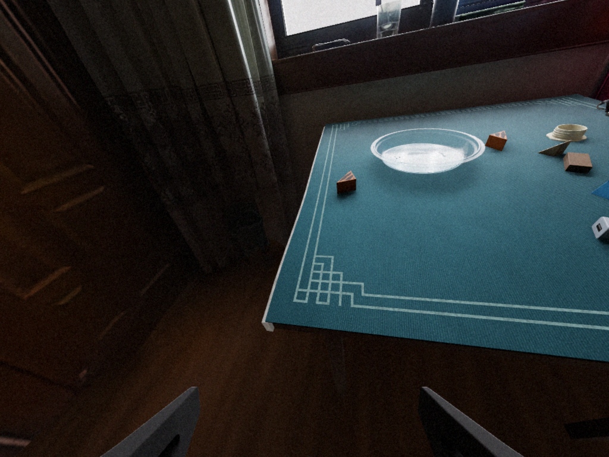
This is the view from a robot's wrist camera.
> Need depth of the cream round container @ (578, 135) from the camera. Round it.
44 cm
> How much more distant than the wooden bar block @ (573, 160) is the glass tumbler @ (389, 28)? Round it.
30 cm
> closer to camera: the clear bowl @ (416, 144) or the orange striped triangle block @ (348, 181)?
The orange striped triangle block
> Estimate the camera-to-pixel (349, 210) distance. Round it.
39 cm
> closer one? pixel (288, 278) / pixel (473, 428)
Pixel (473, 428)
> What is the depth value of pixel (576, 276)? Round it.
23 cm
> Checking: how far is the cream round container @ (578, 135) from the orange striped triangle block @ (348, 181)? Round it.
52 cm
